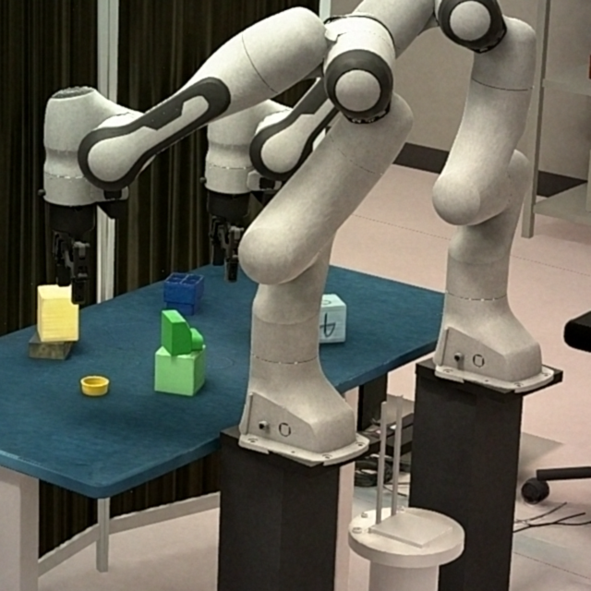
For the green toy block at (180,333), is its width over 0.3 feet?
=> no
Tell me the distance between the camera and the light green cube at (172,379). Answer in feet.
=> 13.0 feet
